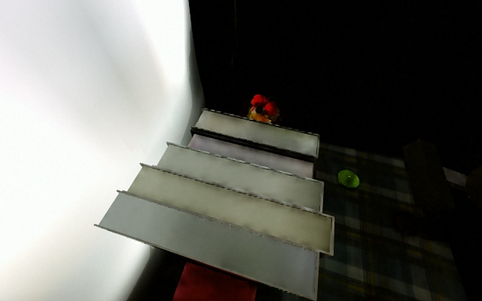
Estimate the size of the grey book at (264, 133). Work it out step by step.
Actual size ≈ 15.3 cm
Endpoints: (199, 118), (319, 147)
Size in pixels = sqrt((319 - 199)^2 + (147 - 118)^2) = 123 px
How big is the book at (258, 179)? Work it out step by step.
Actual size ≈ 15.9 cm
Endpoints: (163, 153), (323, 197)
Size in pixels = sqrt((323 - 163)^2 + (197 - 153)^2) = 166 px
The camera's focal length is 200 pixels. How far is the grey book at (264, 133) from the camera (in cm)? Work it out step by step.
Depth = focal length * actual size / size in pixels = 200 * 15.3 / 123 = 24.9 cm
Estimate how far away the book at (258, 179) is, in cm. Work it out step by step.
Depth = focal length * actual size / size in pixels = 200 * 15.9 / 166 = 19.2 cm
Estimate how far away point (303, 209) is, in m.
0.17
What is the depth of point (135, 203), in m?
0.17
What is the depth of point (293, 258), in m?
0.15
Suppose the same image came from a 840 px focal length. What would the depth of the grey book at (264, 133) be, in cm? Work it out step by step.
Depth = focal length * actual size / size in pixels = 840 * 15.3 / 123 = 104.5 cm
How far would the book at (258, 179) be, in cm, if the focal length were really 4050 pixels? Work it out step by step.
Depth = focal length * actual size / size in pixels = 4050 * 15.9 / 166 = 387.9 cm
